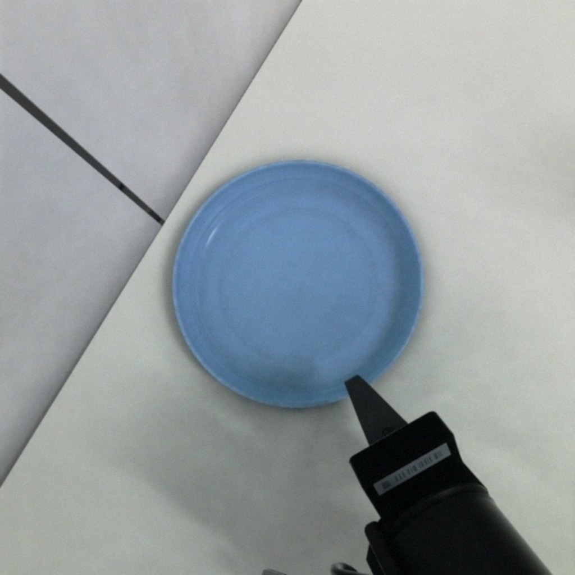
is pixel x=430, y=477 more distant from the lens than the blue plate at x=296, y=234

No

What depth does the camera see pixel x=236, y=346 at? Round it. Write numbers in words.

Thirteen inches

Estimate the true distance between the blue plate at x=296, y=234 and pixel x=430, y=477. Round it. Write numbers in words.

Nine inches

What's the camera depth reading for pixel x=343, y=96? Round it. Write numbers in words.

Fifteen inches

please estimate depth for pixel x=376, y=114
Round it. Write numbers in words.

Fifteen inches

